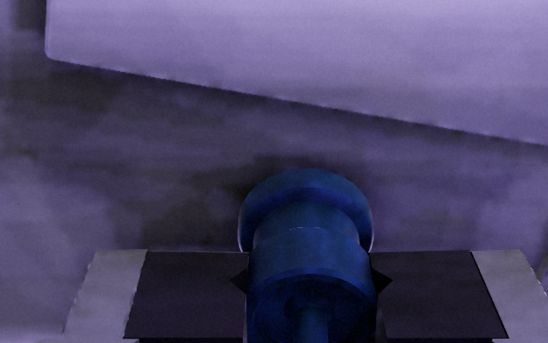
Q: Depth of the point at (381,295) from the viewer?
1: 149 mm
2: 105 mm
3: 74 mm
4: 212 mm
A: 3
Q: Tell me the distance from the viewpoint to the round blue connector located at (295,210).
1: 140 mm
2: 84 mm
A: 2
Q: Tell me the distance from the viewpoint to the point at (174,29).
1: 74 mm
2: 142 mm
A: 1
